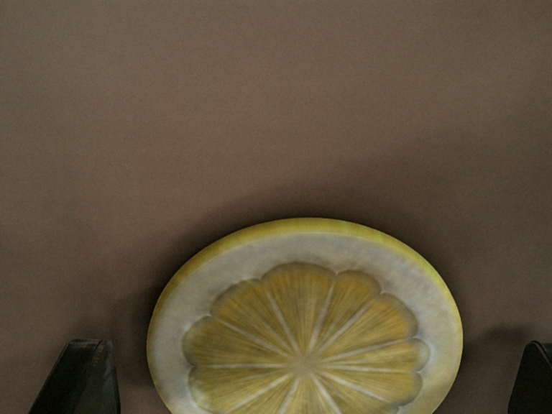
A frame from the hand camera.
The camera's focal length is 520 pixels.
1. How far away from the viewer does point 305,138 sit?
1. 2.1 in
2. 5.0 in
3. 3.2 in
3
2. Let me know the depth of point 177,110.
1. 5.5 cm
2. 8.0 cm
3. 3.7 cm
2
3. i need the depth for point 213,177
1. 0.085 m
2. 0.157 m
1
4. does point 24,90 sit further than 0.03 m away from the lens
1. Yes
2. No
1
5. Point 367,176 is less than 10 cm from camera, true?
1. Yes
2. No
1
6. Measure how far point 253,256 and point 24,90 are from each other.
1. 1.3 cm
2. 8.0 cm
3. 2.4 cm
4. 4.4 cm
4
